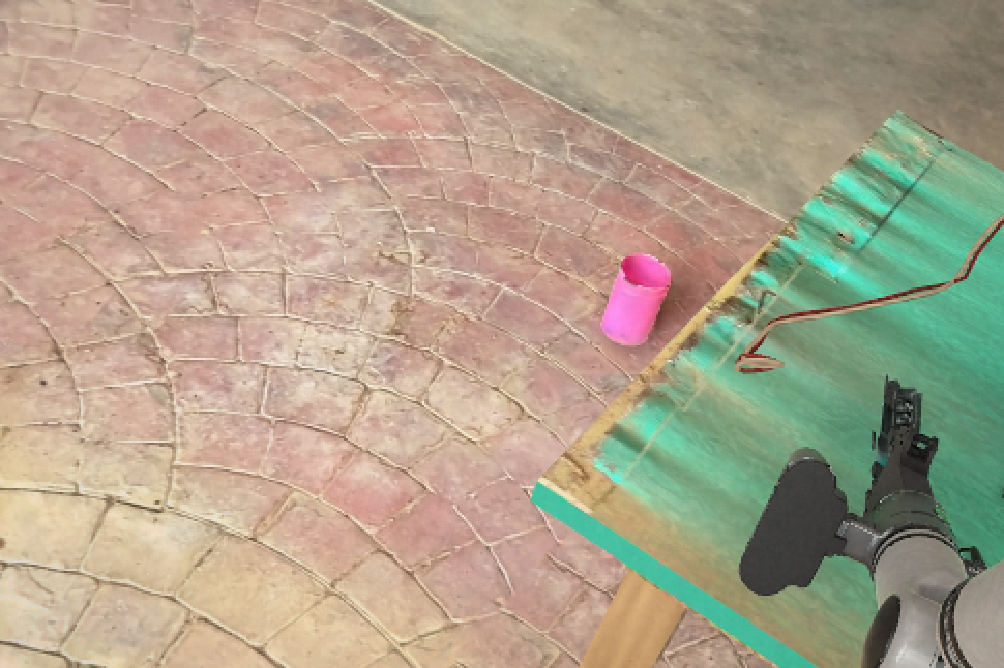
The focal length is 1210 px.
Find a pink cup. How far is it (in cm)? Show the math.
Location: (646, 290)
Edges: (622, 345), (651, 256)
Apparent size = √((651 − 622)² + (345 − 256)²) = 94 px
Real size ≈ 17.7 cm
Distance from the camera = focal length × real size / apparent size = 1210 × 17.7 / 94 = 227.8 cm
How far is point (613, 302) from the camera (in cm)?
226.4
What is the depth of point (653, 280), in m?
2.306
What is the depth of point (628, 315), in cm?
225.5
